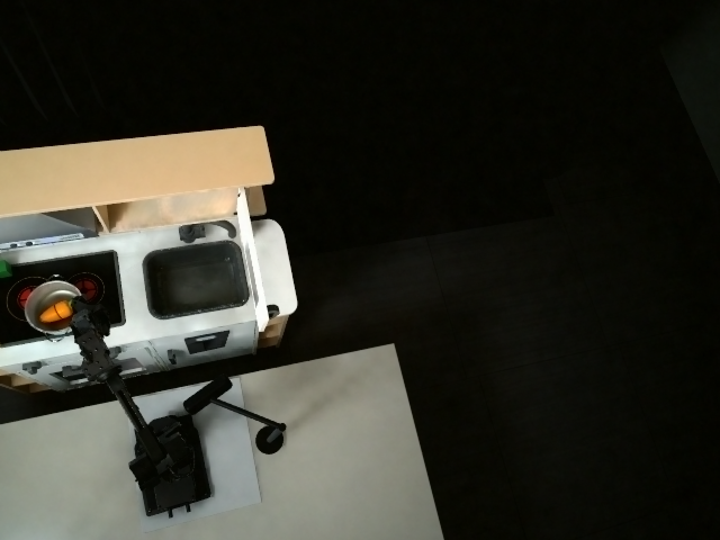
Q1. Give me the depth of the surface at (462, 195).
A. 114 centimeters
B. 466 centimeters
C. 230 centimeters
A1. C.

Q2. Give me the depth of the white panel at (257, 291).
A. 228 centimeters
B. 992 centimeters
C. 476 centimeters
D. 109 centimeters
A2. D.

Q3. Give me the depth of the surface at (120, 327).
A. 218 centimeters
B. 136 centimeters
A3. B.

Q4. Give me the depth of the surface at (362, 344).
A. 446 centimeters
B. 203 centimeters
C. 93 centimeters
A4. B.

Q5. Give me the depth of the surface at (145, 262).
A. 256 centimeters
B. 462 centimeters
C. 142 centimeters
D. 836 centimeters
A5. C.

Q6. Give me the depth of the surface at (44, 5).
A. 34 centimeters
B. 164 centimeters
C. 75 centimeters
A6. B.

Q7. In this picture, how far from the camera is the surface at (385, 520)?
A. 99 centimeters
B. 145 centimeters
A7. B.

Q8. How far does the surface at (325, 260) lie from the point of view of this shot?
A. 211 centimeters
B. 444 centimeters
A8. A.

